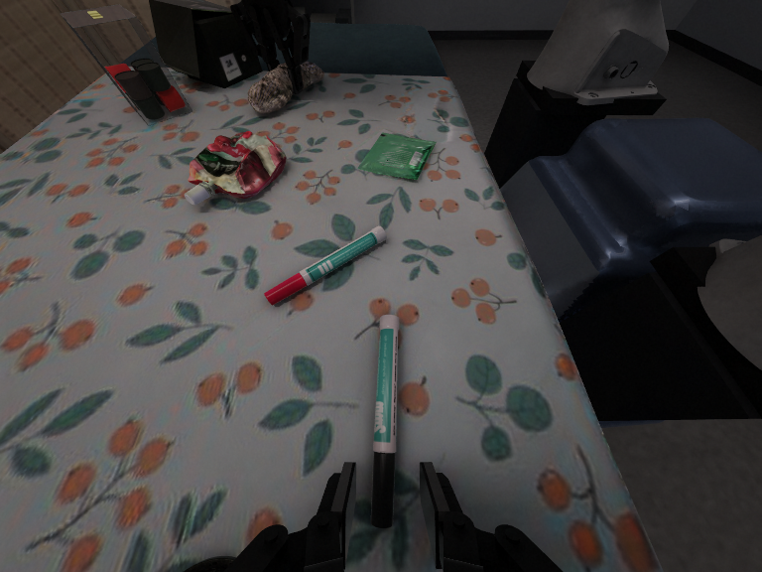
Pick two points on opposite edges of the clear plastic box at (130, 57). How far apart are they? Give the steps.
Real span ~ 7.7 cm
Opposite edges: (108, 76), (151, 42)
Span in pixels = sqrt((151 - 108)**2 + (76 - 42)**2) = 55 px
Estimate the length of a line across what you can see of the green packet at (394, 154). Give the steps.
Real span ~ 8.9 cm
Opposite edges: (369, 150), (426, 161)
Span in pixels = sqrt((426 - 369)**2 + (161 - 150)**2) = 58 px
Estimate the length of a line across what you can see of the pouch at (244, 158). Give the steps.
Real span ~ 10.9 cm
Opposite edges: (209, 194), (267, 136)
Span in pixels = sqrt((267 - 209)**2 + (194 - 136)**2) = 82 px
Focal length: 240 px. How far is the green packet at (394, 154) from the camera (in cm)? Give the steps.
Distance = focal length * real span / span in pixels = 240 * 8.9 / 58 = 36.8 cm
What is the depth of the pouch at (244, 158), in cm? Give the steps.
Distance = focal length * real span / span in pixels = 240 * 10.9 / 82 = 31.9 cm
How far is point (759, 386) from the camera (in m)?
0.192
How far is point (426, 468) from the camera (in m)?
0.130
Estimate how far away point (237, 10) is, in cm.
37.1
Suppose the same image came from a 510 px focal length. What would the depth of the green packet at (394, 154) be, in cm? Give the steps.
Distance = focal length * real span / span in pixels = 510 * 8.9 / 58 = 78.3 cm
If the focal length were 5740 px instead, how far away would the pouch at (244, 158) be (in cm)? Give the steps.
Distance = focal length * real span / span in pixels = 5740 * 10.9 / 82 = 763.0 cm
